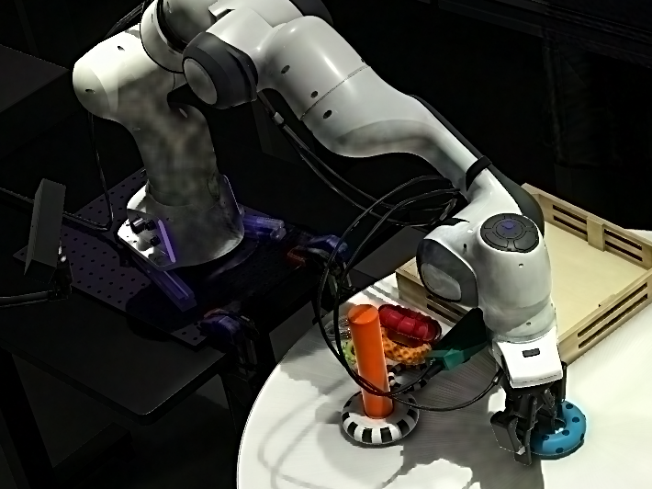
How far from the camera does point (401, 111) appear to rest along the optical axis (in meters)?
2.08

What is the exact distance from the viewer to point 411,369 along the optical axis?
236.9cm

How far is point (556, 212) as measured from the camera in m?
2.57

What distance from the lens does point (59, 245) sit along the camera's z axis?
6.934ft

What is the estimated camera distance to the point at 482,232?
2.00 m

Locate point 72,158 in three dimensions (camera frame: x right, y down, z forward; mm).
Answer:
(-462, -156, 3042)

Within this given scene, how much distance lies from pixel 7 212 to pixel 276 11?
946 mm

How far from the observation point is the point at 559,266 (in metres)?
2.50

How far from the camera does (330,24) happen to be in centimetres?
220.0

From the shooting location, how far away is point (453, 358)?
6.865 feet

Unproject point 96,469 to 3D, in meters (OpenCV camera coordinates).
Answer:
(-0.525, 0.514, 3.827)

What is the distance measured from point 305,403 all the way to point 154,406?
23.3 cm

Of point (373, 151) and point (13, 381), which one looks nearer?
point (373, 151)

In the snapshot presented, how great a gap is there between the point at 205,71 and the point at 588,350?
0.67 m

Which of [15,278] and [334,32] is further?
[15,278]

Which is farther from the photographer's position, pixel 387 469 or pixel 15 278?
pixel 15 278

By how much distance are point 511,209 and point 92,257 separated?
899 millimetres

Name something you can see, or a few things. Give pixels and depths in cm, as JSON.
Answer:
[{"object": "red ring", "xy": [417, 325], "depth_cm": 235.2}]
